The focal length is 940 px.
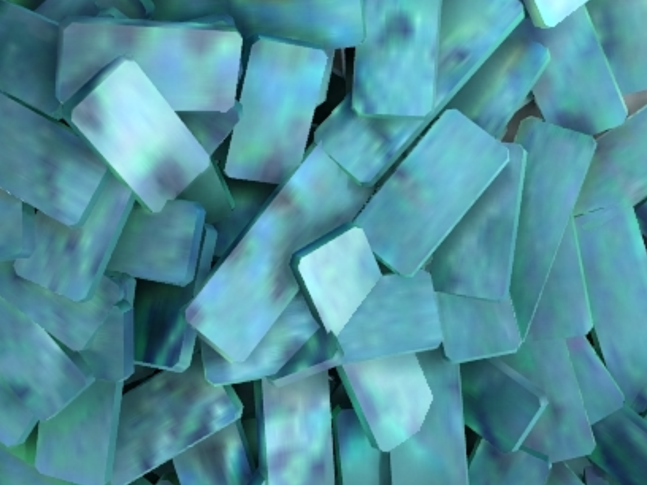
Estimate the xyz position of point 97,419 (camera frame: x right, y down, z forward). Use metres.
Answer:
(-0.033, 0.026, 0.138)

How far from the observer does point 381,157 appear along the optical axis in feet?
0.449

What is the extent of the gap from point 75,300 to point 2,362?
0.017 m

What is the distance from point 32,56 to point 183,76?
2.1 cm

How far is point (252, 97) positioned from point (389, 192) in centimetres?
2.4

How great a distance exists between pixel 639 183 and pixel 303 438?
66 millimetres

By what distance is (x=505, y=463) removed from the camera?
0.154m

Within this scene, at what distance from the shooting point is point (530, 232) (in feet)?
0.491

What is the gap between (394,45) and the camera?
0.134 metres

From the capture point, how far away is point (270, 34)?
0.434 feet

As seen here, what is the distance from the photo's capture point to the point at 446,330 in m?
0.143

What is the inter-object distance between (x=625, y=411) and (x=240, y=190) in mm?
71

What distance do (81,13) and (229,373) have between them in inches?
2.18

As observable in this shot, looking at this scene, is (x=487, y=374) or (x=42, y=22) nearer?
(x=42, y=22)

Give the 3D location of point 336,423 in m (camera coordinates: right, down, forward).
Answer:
(0.002, 0.028, 0.148)

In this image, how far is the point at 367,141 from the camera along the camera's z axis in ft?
0.451

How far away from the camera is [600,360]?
0.155 metres

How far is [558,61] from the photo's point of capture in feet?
0.469

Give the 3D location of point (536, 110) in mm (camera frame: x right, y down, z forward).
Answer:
(34, -21, 154)

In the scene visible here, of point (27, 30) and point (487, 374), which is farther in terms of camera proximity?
point (487, 374)
